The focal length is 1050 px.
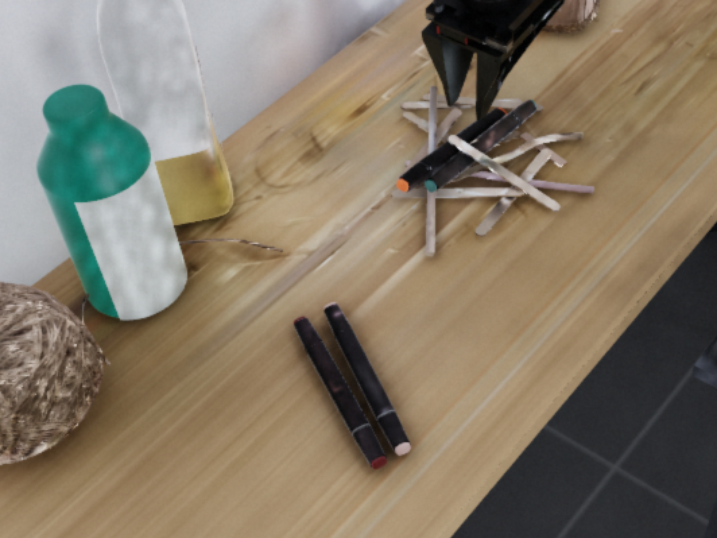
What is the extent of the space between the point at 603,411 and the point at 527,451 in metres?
0.140

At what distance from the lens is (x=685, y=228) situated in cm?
85.4

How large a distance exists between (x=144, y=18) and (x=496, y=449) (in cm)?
39.9

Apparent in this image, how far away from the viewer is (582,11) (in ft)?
3.424

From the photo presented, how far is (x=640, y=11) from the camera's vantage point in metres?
1.071

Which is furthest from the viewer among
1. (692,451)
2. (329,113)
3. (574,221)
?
(692,451)

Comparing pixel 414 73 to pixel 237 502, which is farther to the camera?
pixel 414 73

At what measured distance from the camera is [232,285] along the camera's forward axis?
85.5cm

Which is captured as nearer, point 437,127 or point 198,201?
point 198,201

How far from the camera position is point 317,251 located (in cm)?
87.3

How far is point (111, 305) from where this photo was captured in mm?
826

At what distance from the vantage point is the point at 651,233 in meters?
0.853

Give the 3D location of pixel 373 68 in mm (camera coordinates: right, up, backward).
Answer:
(15, 199, -1044)

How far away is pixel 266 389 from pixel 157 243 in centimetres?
14.0

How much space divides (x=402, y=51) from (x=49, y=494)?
563mm

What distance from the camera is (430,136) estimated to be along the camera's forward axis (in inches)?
36.66

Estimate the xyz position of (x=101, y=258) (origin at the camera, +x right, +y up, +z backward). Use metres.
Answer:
(-0.192, 0.008, -0.786)

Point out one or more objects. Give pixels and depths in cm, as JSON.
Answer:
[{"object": "clear bottle", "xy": [166, 108], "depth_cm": 81.7}, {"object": "black marker", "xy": [352, 353], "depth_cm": 77.5}, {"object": "twine ball", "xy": [4, 397], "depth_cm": 68.5}]
